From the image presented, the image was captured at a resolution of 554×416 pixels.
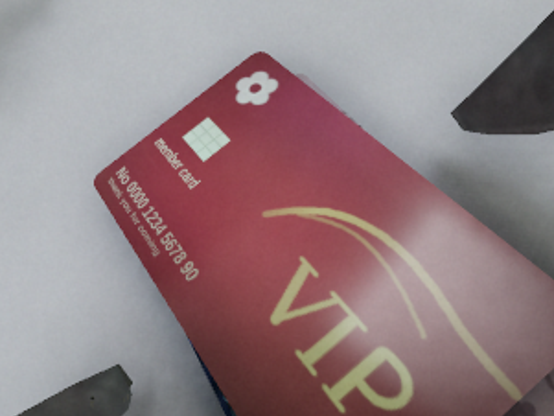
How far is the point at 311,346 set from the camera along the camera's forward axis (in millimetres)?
73

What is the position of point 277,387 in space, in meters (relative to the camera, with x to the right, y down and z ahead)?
(0.000, 0.030, 0.072)

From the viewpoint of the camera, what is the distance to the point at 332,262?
0.08 meters

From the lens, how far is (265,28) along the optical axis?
0.12 metres

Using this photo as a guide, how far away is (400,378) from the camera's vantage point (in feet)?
0.23

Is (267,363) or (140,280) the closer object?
(267,363)

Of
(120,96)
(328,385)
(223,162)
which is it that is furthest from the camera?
(120,96)

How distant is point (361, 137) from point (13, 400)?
9.8 centimetres

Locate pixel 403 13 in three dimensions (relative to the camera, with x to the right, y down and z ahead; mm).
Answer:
(35, -54, 116)

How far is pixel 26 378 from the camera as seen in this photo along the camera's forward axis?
3.62 inches

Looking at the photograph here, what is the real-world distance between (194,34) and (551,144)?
100 millimetres

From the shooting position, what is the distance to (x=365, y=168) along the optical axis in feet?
0.28

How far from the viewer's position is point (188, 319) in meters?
0.08

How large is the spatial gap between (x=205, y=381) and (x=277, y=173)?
0.150ft

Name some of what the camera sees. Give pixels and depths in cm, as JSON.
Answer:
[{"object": "red card", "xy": [288, 242], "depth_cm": 8.2}]

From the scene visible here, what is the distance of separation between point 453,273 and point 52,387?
0.09 meters

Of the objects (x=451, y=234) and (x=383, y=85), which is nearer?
(x=451, y=234)

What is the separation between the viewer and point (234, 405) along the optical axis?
7.2cm
